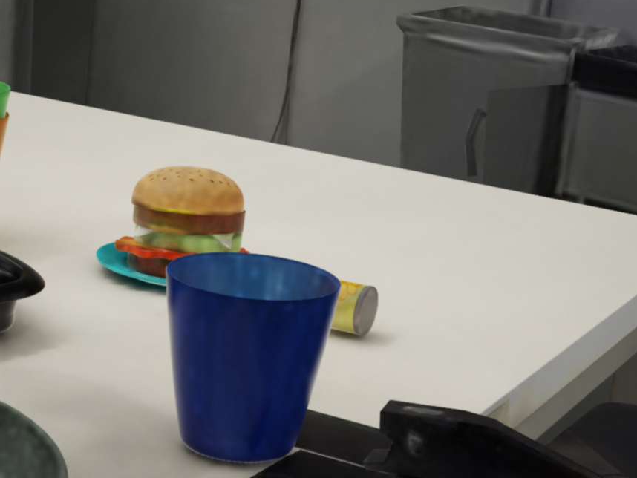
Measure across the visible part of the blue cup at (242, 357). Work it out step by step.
Physical size ≈ 6.7 cm
Opposite edges: (170, 357), (322, 357)
Apparent size = 322 - 170 = 152 px
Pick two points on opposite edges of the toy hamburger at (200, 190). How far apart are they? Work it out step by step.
Physical size ≈ 6.4 cm
Opposite edges: (136, 184), (243, 195)
Apparent size = √((243 - 136)² + (195 - 184)²) = 108 px
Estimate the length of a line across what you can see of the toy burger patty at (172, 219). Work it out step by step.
Physical size ≈ 6.7 cm
Opposite edges: (132, 218), (244, 223)
Apparent size = √((244 - 132)² + (223 - 218)²) = 112 px
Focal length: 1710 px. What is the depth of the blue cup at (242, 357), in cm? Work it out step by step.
Distance = focal length · physical size / apparent size = 1710 · 6.7 / 152 = 75.4 cm
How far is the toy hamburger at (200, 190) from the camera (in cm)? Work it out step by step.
Distance = focal length · physical size / apparent size = 1710 · 6.4 / 108 = 101.3 cm
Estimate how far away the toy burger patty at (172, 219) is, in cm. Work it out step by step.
Distance = focal length · physical size / apparent size = 1710 · 6.7 / 112 = 102.3 cm
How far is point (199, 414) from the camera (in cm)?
74.9
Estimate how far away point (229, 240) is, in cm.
102.2
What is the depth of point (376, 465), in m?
0.712
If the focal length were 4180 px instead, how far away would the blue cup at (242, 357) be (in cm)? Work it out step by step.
Distance = focal length · physical size / apparent size = 4180 · 6.7 / 152 = 184.2 cm
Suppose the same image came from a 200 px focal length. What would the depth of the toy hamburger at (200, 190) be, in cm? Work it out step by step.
Distance = focal length · physical size / apparent size = 200 · 6.4 / 108 = 11.9 cm
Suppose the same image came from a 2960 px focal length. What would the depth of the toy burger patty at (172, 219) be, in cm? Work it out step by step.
Distance = focal length · physical size / apparent size = 2960 · 6.7 / 112 = 177.1 cm
